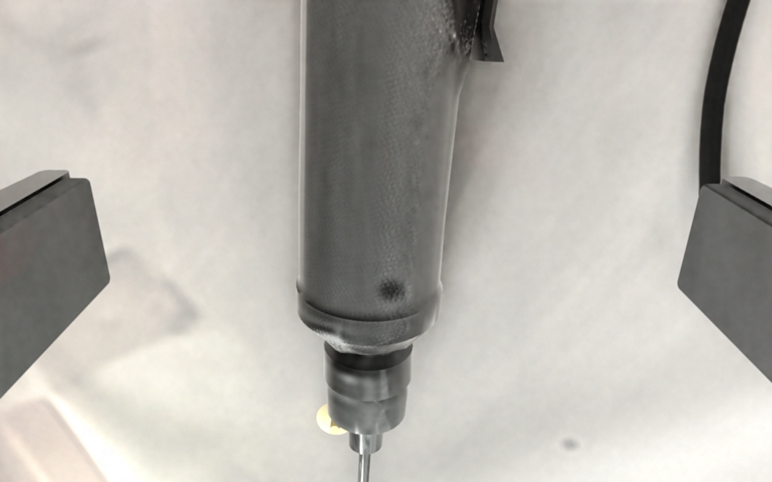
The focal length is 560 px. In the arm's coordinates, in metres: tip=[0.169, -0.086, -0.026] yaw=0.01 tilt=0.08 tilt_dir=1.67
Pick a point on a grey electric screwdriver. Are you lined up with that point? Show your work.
Grey electric screwdriver: pixel (367, 310)
Where the gripper would land: (393, 186)
Error right in the image ≈ -0.005 m
Error up in the image ≈ -0.028 m
Image right, in the arm's axes = (cos(yaw), sin(yaw)) = (cos(0.01), sin(0.01)) = (1.000, 0.010)
Image up, in the arm's axes = (-sin(yaw), cos(yaw)) = (-0.010, 1.000)
Move = error right × image right + error up × image up = -0.005 × (1.000, 0.010) + (-0.028) × (-0.010, 1.000) = (-0.005, -0.028) m
Target = tip + move = (0.169, -0.086) + (-0.005, -0.028) = (0.164, -0.114) m
Distance to move = √((-0.005)² + (-0.028)²) = 0.028 m
Lined up (within 0.02 m)? 0.028 ≥ 0.02, so no
